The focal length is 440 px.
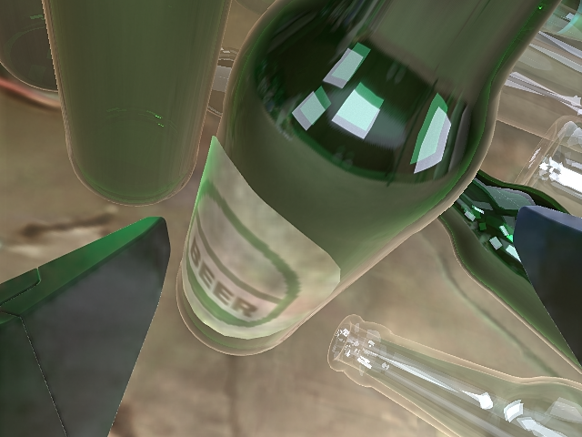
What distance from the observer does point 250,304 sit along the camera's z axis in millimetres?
146

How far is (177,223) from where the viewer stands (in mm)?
239

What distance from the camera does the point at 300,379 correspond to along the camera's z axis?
0.721 ft

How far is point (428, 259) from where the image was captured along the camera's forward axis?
28.2cm

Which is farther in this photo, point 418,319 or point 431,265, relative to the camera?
point 431,265

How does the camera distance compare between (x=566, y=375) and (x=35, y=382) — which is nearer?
(x=35, y=382)

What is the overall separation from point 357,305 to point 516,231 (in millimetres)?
150

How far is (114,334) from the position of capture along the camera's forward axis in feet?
0.272

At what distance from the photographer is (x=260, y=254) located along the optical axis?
0.118 metres

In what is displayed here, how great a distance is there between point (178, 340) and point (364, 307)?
10.4 cm

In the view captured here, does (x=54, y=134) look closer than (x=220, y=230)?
No

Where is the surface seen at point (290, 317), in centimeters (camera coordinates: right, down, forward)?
(0.0, 3.5, 15.4)

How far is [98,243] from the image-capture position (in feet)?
0.289

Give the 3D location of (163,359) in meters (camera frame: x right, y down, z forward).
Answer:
(-0.059, 0.065, 0.204)

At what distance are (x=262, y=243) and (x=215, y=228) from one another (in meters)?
0.021

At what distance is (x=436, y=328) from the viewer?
0.259 meters
